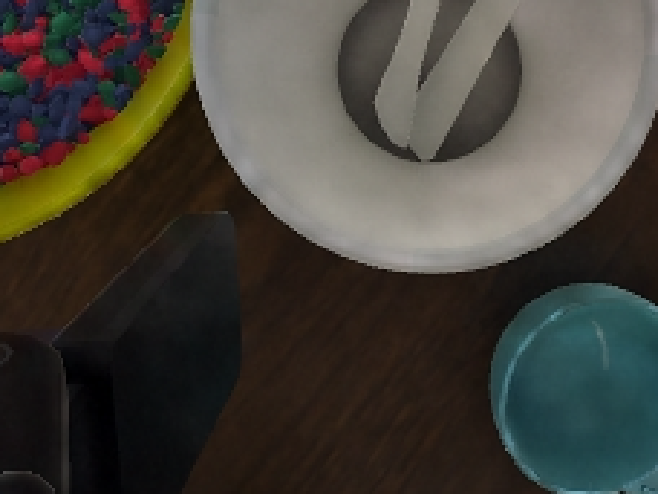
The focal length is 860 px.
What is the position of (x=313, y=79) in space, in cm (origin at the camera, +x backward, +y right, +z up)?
(-23.1, -0.4, 4.5)

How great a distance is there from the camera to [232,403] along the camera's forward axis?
28.7 cm

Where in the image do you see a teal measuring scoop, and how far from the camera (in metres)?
(567,391), 0.271 metres

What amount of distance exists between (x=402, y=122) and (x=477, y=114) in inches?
1.19

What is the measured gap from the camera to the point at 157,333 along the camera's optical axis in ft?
0.272

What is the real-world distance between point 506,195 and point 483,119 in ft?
0.243

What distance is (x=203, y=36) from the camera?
15.8 cm

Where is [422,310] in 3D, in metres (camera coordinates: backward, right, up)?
(-0.276, 0.030, -0.020)

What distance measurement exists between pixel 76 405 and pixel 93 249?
22.1 centimetres

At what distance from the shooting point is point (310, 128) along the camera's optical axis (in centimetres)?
21.1

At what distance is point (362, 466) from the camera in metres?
0.286

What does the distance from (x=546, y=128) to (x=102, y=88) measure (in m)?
0.120

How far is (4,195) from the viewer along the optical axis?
0.234 m

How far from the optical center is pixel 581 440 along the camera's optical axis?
26.6cm

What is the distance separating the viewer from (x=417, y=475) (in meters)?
0.284
